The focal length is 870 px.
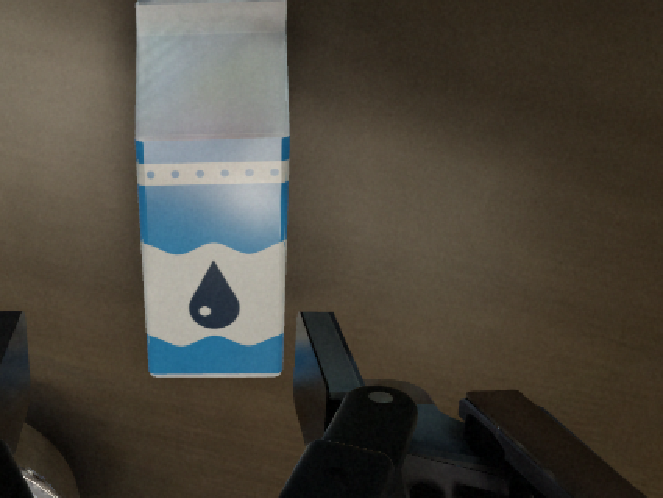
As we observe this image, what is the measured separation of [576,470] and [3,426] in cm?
9.6

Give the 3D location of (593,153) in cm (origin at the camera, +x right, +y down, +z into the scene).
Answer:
(7.6, -2.8, 27.9)

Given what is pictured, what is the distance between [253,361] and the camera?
9.94 inches

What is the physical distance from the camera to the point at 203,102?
21.9 cm

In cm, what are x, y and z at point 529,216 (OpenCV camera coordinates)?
(5.9, -1.0, 28.7)

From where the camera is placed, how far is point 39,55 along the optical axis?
240 mm

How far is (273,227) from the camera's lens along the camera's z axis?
0.232m

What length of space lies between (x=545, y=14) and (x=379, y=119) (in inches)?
2.04

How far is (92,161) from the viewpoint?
0.845 feet

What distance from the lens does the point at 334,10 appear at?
24.6 centimetres

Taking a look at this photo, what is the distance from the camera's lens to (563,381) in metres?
0.321

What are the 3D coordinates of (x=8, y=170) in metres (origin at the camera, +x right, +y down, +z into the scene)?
(-0.098, -0.024, 0.255)

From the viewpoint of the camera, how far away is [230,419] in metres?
0.313

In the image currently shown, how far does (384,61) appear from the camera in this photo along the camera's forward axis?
255 mm
